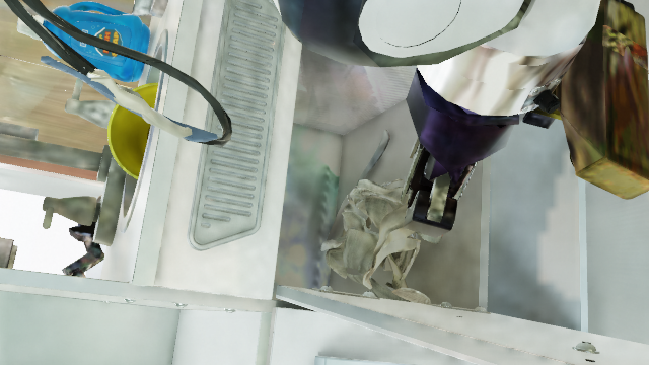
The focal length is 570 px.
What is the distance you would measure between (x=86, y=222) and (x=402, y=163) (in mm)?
319

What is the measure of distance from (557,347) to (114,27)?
1.790ft

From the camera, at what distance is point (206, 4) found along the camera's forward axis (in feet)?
1.28

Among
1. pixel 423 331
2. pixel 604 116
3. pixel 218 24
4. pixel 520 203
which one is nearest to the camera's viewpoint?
pixel 423 331

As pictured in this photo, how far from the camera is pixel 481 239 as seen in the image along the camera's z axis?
464 mm

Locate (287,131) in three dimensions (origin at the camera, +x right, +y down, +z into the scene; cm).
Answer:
(-2.6, -3.6, 39.7)

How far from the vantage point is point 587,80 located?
328 millimetres

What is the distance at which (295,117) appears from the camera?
2.332 feet

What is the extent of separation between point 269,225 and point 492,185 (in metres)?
0.34

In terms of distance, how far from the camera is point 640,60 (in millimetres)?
347

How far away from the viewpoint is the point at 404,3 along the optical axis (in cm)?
20.3

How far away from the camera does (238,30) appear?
393 mm

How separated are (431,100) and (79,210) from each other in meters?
0.36

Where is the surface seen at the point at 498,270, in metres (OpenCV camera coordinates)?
(0.183, 0.092, 0.597)

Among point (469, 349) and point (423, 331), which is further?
point (423, 331)

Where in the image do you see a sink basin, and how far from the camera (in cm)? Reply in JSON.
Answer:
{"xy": [127, 205], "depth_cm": 48.9}

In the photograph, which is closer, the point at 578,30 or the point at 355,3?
the point at 355,3

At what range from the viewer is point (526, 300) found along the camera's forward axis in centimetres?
55.3
